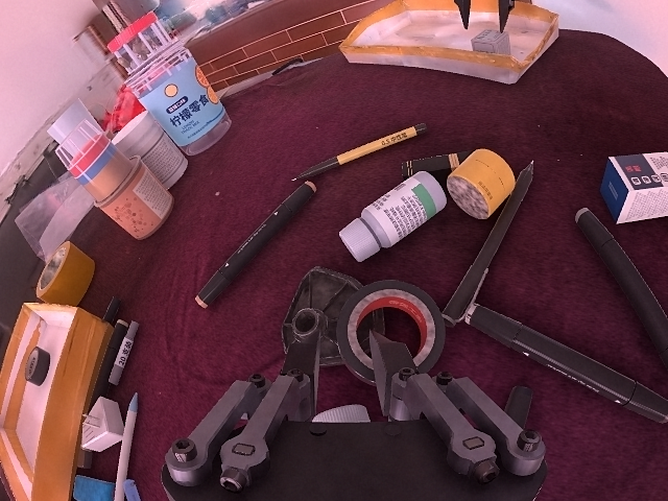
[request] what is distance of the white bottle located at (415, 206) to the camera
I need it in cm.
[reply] I'd estimate 21.9 centimeters.
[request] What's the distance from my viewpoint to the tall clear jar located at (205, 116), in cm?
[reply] The camera is 44.1 centimeters from the tall clear jar located at (205, 116).
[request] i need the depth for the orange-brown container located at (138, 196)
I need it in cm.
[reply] The orange-brown container located at (138, 196) sits about 35.6 centimeters away.
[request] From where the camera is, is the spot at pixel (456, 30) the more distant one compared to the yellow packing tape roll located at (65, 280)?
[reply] Yes
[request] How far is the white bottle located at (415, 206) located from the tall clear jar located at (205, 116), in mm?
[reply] Looks like 376 millimeters.
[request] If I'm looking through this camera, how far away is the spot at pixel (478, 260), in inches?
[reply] About 7.8 inches from the camera.
